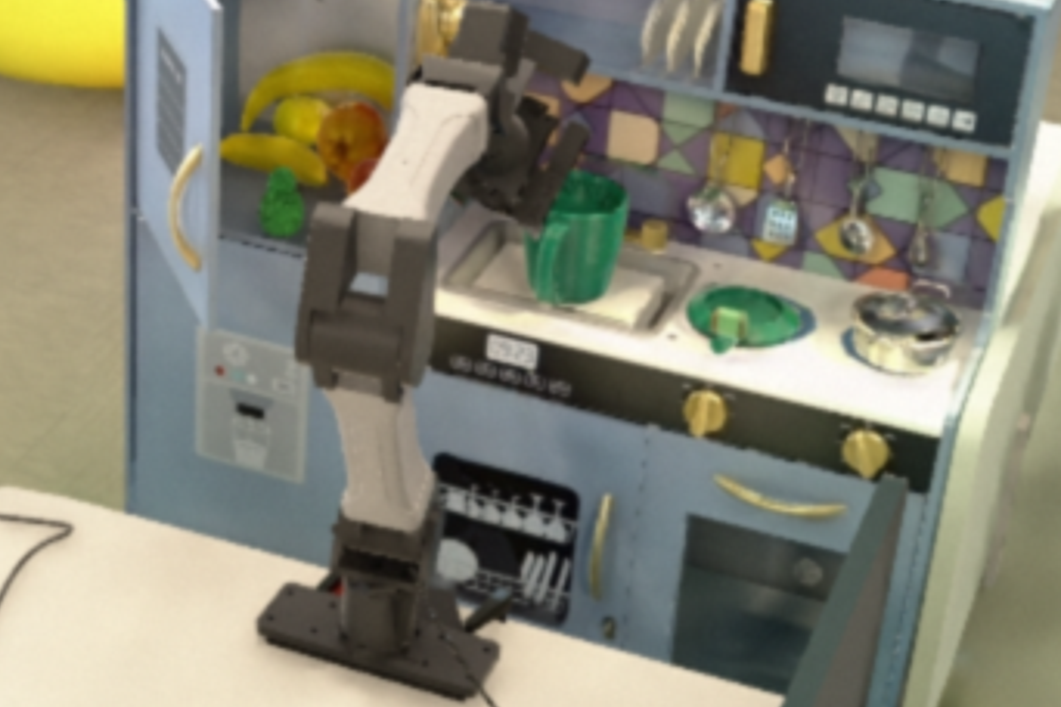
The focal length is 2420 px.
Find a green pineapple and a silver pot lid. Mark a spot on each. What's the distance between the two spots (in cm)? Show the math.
Green pineapple: at (283, 215), depth ~ 227.2 cm
Silver pot lid: at (926, 311), depth ~ 219.2 cm
Gap in the image plane ~ 59.1 cm
Depth gap = 227.2 - 219.2 = 8.0 cm
Distance = sqrt(gap in the image plane**2 + depth gap**2) = sqrt(59.1**2 + 8.0**2) = 59.6 cm
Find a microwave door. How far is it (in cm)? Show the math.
Location: (879, 29)
Opposite edges: (735, 28), (1023, 82)
Size in pixels = sqrt((1023 - 735)**2 + (82 - 28)**2) = 293 px
Actual size ~ 25.1 cm
Depth = focal length * actual size / size in pixels = 2420 * 25.1 / 293 = 207.3 cm
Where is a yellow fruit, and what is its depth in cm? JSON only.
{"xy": [286, 150], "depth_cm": 238.0}
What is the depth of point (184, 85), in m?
2.09
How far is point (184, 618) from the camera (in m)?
2.07
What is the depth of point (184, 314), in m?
2.37
